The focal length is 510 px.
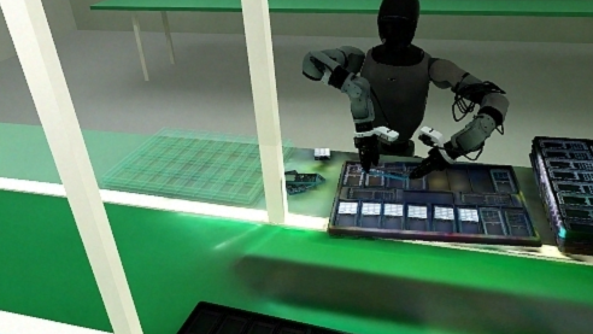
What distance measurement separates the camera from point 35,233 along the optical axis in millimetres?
1424

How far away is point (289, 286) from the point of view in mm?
1170

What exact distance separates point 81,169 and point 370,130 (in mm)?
802

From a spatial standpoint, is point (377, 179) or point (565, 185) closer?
point (565, 185)

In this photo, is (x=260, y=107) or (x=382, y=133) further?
(x=382, y=133)

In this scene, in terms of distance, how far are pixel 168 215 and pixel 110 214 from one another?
17.4cm

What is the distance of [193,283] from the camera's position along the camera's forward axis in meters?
1.20

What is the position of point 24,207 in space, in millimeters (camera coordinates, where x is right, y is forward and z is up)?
(-811, 1543, -123)

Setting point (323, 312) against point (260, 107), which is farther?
point (260, 107)

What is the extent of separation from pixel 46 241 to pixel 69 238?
0.06 m

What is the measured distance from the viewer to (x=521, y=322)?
3.377 ft

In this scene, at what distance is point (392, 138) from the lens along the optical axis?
4.465 feet

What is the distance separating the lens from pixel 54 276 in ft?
4.12

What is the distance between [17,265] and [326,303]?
79.4 centimetres

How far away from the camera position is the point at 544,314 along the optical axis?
1045 millimetres

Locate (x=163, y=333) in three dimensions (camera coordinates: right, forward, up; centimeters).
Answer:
(-27.9, 107.1, -35.0)

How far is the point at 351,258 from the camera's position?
48.87 inches

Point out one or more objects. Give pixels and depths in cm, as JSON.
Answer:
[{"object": "translucent green tray", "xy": [253, 180], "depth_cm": 152.8}, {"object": "white upright post", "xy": [274, 195], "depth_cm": 133.4}, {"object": "stacked black tray", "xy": [580, 229], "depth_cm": 119.1}, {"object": "slotted work tray", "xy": [468, 175], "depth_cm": 152.2}]
